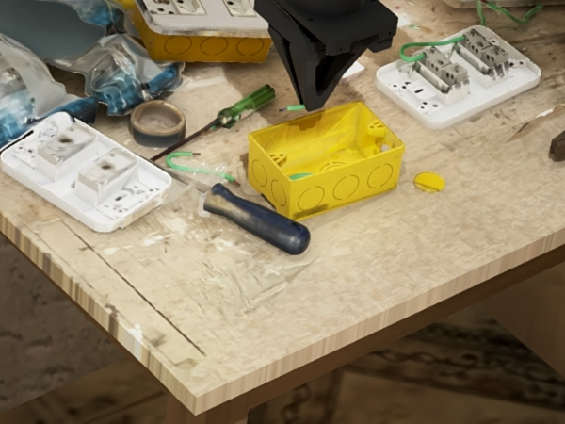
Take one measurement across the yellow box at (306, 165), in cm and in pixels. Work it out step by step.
Real size ≈ 12.1 cm
Opposite edges: (249, 184), (397, 137)
Apparent size = √((397 - 249)² + (184 - 137)²) = 155 px
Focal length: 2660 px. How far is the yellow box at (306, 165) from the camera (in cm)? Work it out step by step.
Depth = focal length × real size / apparent size = 2660 × 12.1 / 155 = 207.7 cm
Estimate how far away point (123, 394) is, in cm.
298.5
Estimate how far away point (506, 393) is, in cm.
303.2
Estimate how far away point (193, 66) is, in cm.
220.3
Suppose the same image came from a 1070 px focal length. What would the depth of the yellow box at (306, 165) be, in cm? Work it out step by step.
Depth = focal length × real size / apparent size = 1070 × 12.1 / 155 = 83.5 cm
